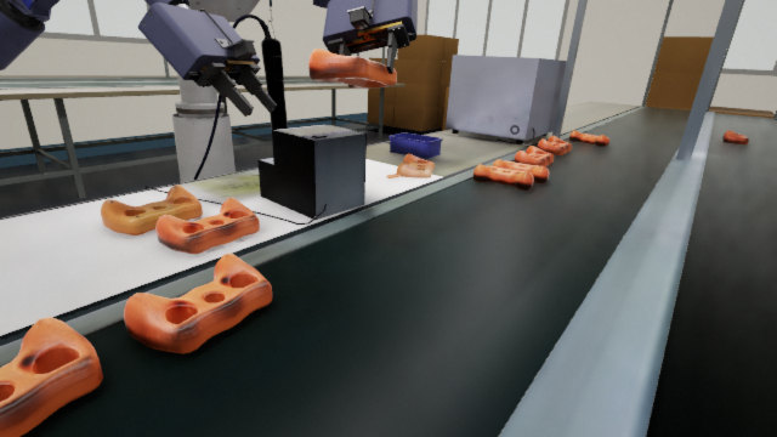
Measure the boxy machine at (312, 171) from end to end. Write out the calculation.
True span ~ 21.3 cm
Edges: (258, 171), (365, 171)
Span in the image = 365 - 258 = 107 px
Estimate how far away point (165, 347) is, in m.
0.386
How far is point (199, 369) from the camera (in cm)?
37.4
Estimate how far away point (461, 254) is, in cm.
62.5
